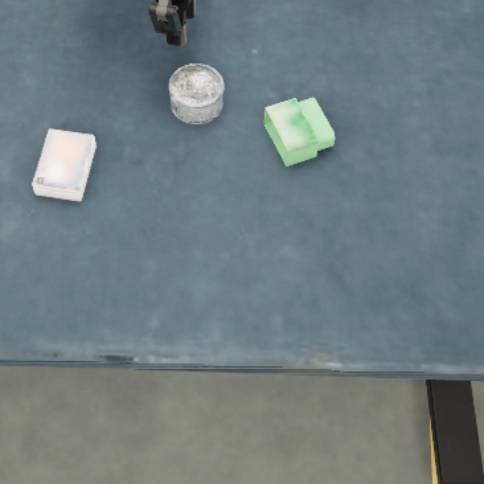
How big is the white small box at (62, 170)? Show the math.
True size ≈ 7.6 cm
Endpoints: (55, 198), (73, 132)
Apparent size = √((73 - 55)² + (198 - 132)²) = 68 px
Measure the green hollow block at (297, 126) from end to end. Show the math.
True size ≈ 6.8 cm
Endpoints: (285, 101), (313, 157)
Apparent size = √((313 - 285)² + (157 - 101)²) = 63 px
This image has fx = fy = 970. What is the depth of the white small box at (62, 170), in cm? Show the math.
Distance = focal length · true size / apparent size = 970 · 7.6 / 68 = 108.4 cm
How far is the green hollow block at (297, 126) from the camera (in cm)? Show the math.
Distance = focal length · true size / apparent size = 970 · 6.8 / 63 = 104.7 cm
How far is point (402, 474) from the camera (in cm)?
159.8
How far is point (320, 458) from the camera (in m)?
1.620
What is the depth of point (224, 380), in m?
1.704
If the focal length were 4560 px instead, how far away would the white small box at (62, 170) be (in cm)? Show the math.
Distance = focal length · true size / apparent size = 4560 · 7.6 / 68 = 509.6 cm
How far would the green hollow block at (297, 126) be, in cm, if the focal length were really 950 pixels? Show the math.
Distance = focal length · true size / apparent size = 950 · 6.8 / 63 = 102.5 cm
